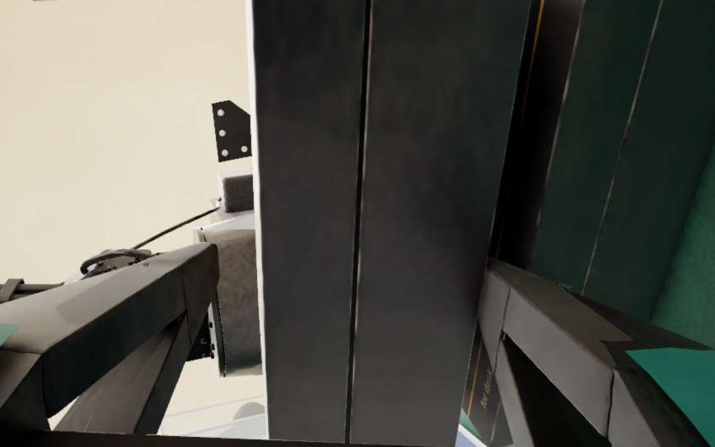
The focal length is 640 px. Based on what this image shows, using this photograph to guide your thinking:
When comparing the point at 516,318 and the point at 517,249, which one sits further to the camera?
the point at 517,249

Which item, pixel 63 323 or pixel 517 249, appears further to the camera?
pixel 517 249

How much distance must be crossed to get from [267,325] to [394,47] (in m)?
0.068

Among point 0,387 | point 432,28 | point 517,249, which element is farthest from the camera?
point 517,249

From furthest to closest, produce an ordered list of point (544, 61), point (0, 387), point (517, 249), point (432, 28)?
point (517, 249) > point (544, 61) > point (432, 28) > point (0, 387)

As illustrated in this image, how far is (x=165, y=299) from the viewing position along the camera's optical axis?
5.15 inches

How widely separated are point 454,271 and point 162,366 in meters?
0.067

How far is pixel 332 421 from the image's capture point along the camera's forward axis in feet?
0.544

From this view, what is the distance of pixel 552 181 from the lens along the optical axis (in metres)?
0.150

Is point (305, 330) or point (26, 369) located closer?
point (26, 369)

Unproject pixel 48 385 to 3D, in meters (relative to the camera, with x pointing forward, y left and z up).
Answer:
(0.090, 0.043, -0.022)

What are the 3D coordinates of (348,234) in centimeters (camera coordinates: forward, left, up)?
(13.7, 0.2, -0.2)

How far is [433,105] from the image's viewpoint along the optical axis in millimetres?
125

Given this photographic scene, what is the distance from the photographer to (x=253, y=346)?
0.478 m

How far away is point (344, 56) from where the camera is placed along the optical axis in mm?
117

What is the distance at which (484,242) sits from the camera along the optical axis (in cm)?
14.5

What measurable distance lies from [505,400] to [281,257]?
0.057 m

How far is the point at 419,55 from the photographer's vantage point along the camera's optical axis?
0.119 metres

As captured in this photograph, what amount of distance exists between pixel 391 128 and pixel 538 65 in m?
0.044

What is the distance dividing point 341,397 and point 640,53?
10.8 centimetres

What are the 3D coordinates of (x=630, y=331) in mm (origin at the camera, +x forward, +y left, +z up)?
(106, -46, -18)

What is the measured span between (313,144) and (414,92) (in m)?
0.022

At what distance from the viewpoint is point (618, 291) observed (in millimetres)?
180
